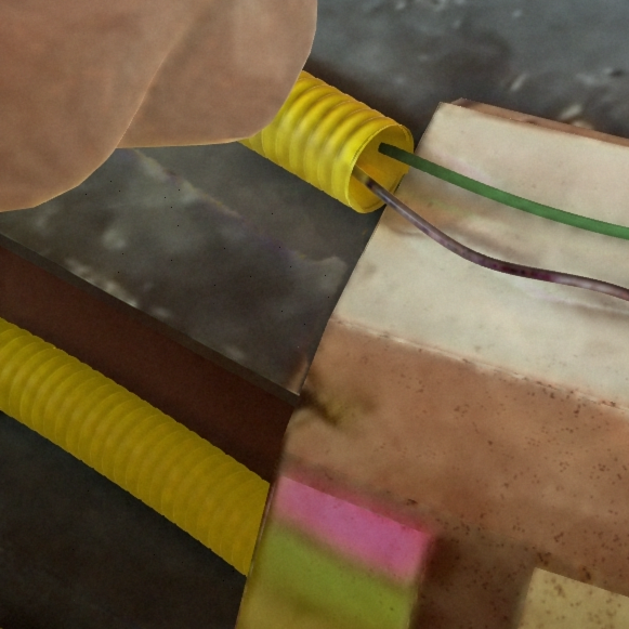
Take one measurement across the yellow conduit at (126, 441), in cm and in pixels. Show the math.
Real size: about 2.3 cm
Opposite edges: (104, 475), (151, 405)
Size in pixels = sqrt((151 - 104)^2 + (475 - 405)^2) = 84 px
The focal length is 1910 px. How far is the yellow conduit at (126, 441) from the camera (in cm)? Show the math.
Distance = focal length * real size / size in pixels = 1910 * 2.3 / 84 = 52.3 cm
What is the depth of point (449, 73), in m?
0.52
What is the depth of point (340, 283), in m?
0.48
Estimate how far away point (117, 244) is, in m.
0.49
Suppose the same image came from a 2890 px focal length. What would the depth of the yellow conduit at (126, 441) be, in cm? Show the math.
Distance = focal length * real size / size in pixels = 2890 * 2.3 / 84 = 79.1 cm
